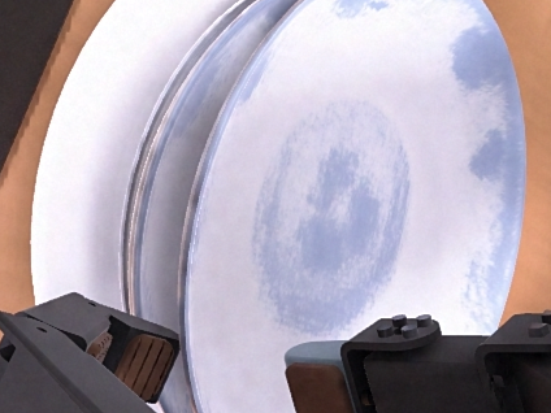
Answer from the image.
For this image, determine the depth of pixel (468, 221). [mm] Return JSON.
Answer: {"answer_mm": 332}
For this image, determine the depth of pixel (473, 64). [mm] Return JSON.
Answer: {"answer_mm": 298}
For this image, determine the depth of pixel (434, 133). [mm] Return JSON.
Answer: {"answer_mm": 310}
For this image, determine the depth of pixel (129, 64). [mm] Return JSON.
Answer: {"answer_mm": 233}
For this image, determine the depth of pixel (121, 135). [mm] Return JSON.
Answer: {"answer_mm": 244}
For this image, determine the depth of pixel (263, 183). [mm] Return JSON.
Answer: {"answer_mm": 239}
